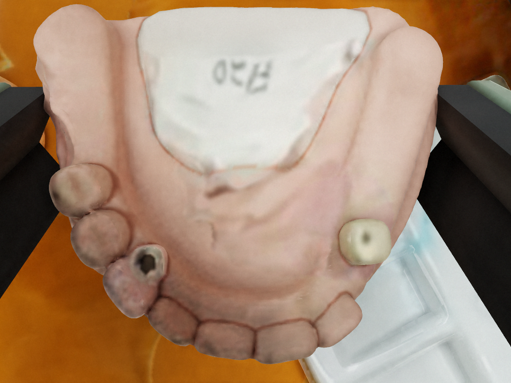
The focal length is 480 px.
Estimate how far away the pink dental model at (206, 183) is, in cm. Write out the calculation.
True size ≈ 5.8 cm
Endpoints: (49, 183), (421, 185)
Apparent size = √((421 − 49)² + (185 − 183)²) = 372 px
Distance from the camera = focal length × true size / apparent size = 480 × 5.8 / 372 = 7.5 cm
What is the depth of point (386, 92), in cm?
7.7
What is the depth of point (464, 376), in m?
0.200
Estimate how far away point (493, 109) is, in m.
0.075
